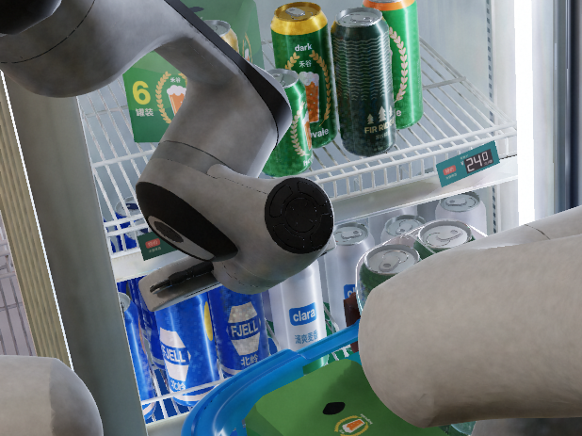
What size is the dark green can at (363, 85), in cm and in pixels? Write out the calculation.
Physical size ≈ 17.3 cm
Opposite edges: (357, 7), (369, 157)
Size in pixels = sqrt((369 - 357)^2 + (157 - 7)^2) = 150 px
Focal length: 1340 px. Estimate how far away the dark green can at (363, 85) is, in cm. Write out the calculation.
Distance from the camera = focal length * physical size / size in pixels = 1340 * 17.3 / 150 = 154.5 cm
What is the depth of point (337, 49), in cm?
150.8
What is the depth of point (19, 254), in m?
1.31
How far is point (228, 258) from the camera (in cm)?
124.1
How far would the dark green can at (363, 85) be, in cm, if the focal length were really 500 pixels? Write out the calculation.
Distance from the camera = focal length * physical size / size in pixels = 500 * 17.3 / 150 = 57.7 cm
